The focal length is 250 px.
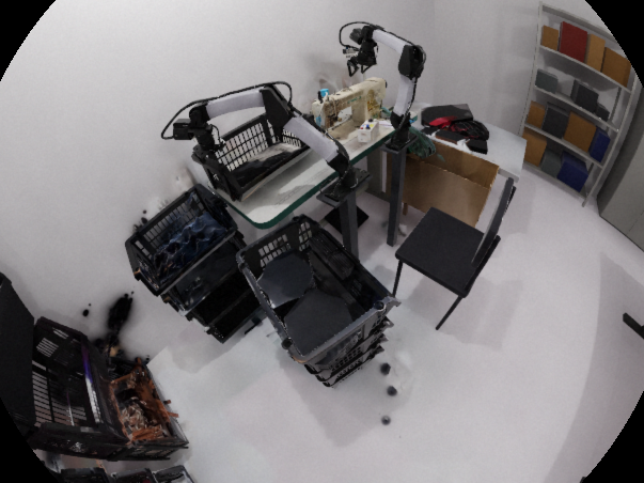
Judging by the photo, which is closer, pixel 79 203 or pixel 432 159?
pixel 79 203

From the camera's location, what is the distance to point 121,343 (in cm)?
105.7

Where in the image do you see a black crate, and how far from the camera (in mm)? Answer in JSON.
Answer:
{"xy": [236, 184], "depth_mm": 802}

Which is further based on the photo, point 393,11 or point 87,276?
point 393,11

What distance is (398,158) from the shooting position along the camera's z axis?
1.11 m

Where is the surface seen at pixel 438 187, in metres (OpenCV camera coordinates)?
(0.627, -0.289, 1.201)

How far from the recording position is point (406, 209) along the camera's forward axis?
5.746ft

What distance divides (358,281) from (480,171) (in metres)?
1.05

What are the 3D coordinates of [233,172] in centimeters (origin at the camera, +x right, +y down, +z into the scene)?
(-41.2, -32.0, 106.2)

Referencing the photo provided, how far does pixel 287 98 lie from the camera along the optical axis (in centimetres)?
121.7

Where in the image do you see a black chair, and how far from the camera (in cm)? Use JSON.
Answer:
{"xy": [465, 254], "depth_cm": 96.3}

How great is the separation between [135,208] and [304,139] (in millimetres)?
831

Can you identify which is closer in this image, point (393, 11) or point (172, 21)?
point (172, 21)

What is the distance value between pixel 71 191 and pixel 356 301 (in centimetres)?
121.7

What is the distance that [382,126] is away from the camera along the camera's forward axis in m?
1.20

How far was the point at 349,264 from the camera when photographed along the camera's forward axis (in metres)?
0.82

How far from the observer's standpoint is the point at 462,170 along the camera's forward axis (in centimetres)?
128.4

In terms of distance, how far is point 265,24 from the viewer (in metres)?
0.86

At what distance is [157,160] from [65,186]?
1.453 feet
